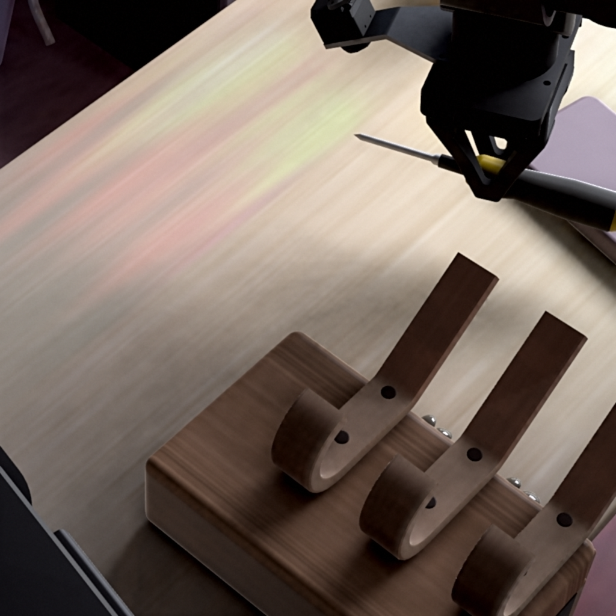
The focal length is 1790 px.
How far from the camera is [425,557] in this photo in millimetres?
859

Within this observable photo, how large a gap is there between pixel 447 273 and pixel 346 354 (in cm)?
11.1

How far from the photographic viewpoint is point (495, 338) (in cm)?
101.5

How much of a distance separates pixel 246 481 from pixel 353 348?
15.1cm

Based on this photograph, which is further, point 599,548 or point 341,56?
point 599,548

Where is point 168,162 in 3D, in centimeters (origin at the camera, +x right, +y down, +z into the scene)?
(-8.4, -8.8, 108.2)

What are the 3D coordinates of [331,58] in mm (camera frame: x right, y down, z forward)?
(15, -160, 1146)

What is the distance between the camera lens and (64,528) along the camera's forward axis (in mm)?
920

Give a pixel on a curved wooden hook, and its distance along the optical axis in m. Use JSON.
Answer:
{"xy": [302, 441], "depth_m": 0.838}

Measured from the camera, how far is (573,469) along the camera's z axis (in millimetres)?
872

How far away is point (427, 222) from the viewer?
3.495 feet

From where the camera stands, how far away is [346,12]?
95.8cm

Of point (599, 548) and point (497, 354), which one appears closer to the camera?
point (497, 354)

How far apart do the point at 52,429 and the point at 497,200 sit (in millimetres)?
282

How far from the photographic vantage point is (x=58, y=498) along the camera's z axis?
0.931m

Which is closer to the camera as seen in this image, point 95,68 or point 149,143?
point 149,143

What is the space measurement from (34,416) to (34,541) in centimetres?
39.0

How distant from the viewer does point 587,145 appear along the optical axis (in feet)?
3.577
